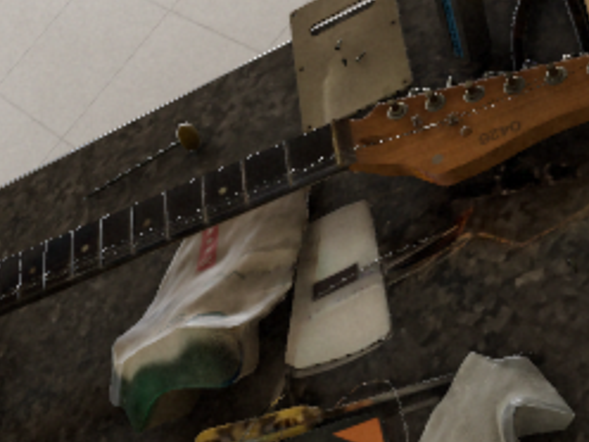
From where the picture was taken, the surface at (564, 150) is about 0.873 m away.
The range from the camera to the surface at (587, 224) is 0.833 m.
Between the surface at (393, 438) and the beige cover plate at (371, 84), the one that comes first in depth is the surface at (393, 438).
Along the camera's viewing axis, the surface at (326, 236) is 0.936 m out.
